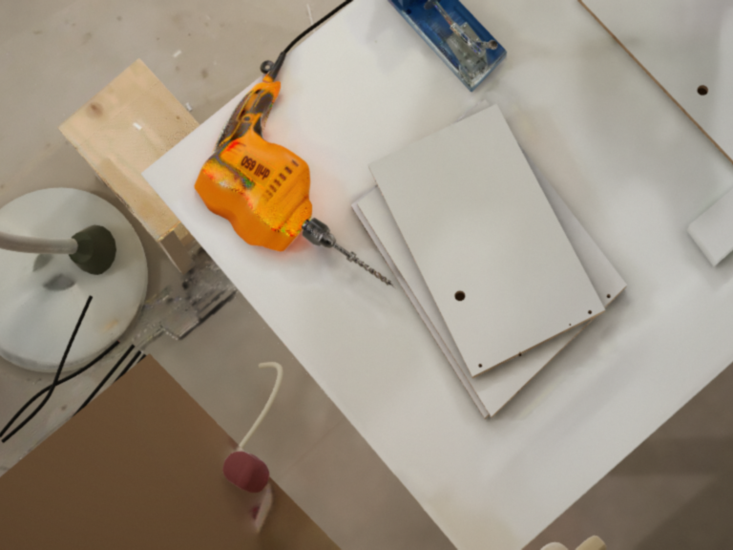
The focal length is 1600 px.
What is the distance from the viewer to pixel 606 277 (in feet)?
8.32

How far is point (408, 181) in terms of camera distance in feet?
8.47

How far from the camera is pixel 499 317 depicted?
8.242 ft

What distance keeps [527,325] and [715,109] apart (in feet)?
1.57

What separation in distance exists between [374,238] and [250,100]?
31.4 cm

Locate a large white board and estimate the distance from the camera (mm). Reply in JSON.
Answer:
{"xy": [509, 304], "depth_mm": 2517}

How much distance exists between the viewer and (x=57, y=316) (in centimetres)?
341.0

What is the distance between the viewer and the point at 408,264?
2.57m

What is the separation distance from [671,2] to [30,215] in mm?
1530

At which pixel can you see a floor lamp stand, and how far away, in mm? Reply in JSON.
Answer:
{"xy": [77, 253], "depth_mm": 3386}

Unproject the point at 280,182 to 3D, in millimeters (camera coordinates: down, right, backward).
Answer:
(-149, -140, -2585)

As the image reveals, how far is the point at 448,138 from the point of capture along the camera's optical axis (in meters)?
2.60

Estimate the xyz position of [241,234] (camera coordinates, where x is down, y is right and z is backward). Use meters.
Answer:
(-0.067, -0.205, -2.623)

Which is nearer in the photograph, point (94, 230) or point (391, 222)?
point (391, 222)

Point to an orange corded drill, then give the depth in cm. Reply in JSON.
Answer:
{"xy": [236, 182], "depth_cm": 260.0}

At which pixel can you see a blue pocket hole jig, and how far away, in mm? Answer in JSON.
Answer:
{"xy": [471, 65], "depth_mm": 2650}

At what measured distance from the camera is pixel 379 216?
8.502 feet

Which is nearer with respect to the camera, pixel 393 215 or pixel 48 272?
pixel 393 215

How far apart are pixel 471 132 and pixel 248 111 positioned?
0.37 m

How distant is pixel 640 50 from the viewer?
264.4 centimetres
